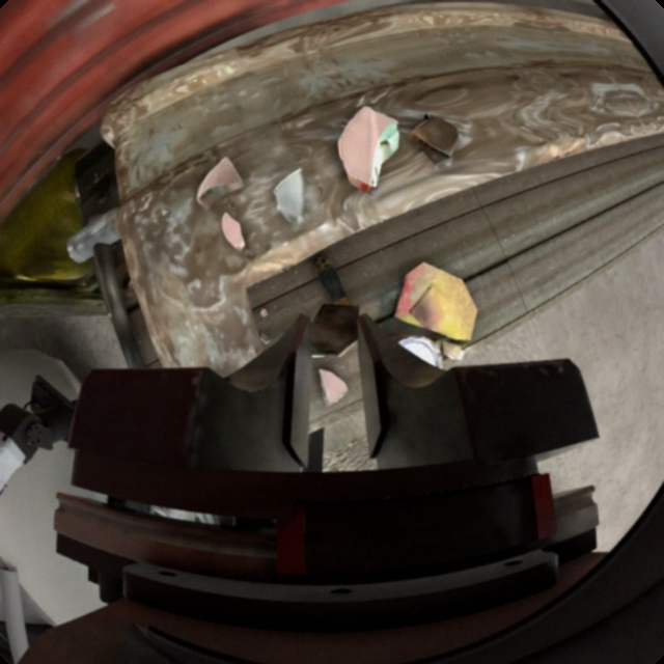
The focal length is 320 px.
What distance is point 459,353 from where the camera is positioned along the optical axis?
0.44 metres

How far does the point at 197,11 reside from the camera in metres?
0.22

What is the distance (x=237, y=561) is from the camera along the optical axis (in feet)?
0.10

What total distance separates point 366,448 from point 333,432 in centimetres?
14.3

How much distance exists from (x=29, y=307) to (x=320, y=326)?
93.5 cm

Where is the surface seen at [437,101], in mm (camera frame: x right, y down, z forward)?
(94, -206, 222)

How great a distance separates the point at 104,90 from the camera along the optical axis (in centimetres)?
24.7

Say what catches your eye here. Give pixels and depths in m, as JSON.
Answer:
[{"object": "grey chip", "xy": [287, 188], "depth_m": 0.216}, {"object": "oval pink chip", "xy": [229, 232], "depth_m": 0.218}, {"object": "chunky chip", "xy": [341, 329], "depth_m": 0.147}]

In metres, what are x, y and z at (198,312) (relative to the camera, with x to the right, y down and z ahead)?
(-0.101, -0.015, 0.229)

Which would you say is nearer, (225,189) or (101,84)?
(225,189)

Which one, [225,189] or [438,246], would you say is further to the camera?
[438,246]

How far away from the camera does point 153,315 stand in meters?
0.24

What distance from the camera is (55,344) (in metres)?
1.20

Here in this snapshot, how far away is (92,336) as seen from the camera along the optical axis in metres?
1.19

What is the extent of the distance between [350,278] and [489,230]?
0.773ft

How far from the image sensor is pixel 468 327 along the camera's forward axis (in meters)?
0.45

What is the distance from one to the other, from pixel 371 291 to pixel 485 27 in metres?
0.42
